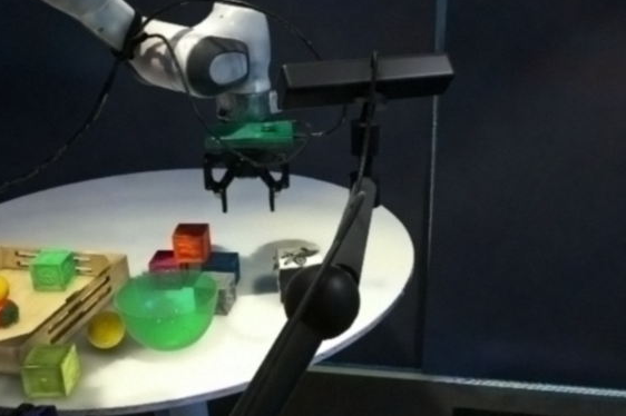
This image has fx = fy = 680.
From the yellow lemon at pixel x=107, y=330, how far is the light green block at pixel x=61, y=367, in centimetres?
The vector from the yellow lemon at pixel x=107, y=330 to the light green block at pixel x=61, y=367 has a length of 10.8 centimeters.
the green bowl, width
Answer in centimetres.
The width across the green bowl works out to 13.8 centimeters.
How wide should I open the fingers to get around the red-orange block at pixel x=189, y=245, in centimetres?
The estimated width of the red-orange block at pixel x=189, y=245 is 6.8 centimeters.
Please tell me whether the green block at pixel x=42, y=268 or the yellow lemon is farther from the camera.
Given the green block at pixel x=42, y=268 and the yellow lemon, the farther one from the lens is the green block.
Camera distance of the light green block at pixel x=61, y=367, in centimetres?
Measured from the camera, the light green block at pixel x=61, y=367 is 91.4 centimeters away.
